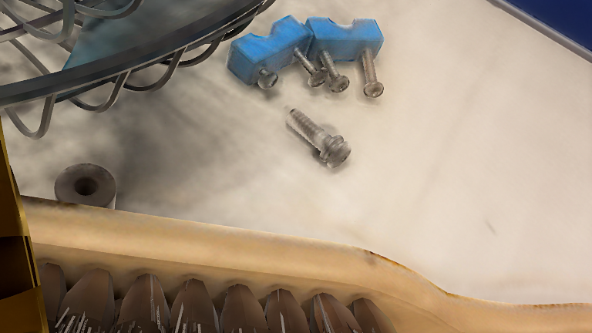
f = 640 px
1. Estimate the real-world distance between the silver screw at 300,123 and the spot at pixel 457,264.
~61 millimetres.
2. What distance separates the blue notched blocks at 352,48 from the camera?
~216 millimetres.
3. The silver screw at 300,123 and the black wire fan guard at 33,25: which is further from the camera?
The silver screw.
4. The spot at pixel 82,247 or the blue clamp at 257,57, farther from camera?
The blue clamp at 257,57.
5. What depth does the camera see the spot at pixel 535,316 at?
~148 millimetres.
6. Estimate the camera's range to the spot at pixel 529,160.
~217 millimetres.
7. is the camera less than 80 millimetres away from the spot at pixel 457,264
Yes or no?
No.
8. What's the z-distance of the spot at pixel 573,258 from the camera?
~196 millimetres.
